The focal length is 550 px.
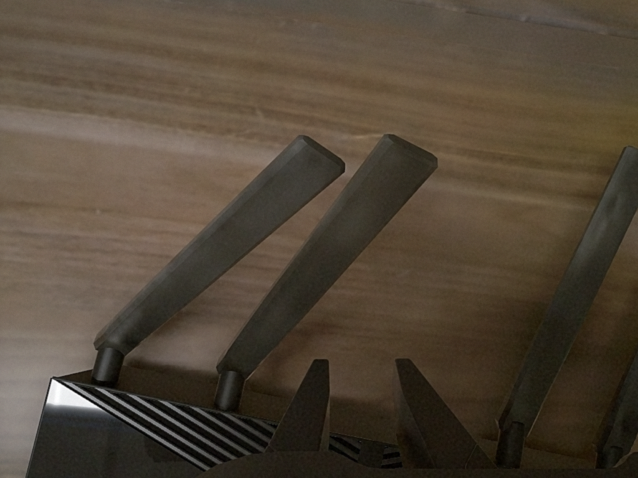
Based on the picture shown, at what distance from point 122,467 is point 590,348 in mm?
228

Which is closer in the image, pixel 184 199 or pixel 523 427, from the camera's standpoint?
pixel 523 427

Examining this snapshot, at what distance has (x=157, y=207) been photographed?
10.27 inches

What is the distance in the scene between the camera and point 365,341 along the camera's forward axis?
0.870 ft

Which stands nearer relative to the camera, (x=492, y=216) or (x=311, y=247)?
(x=311, y=247)

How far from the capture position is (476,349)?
0.891 feet

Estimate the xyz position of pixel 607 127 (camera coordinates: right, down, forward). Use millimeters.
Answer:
(157, -60, 296)

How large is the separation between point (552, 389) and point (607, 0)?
217mm

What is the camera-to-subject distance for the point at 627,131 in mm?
298

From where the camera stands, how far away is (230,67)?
0.27 meters

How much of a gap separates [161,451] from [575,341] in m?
0.21

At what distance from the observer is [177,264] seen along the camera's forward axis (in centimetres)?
18.2

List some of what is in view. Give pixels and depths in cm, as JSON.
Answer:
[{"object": "black router", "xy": [83, 441], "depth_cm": 21.2}]

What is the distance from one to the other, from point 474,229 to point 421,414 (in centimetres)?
17.3

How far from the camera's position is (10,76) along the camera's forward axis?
0.26m

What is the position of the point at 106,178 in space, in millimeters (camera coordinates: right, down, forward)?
(-101, -29, 259)

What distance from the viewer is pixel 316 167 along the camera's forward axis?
147 millimetres

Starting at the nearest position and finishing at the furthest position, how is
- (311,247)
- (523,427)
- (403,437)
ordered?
(403,437), (311,247), (523,427)
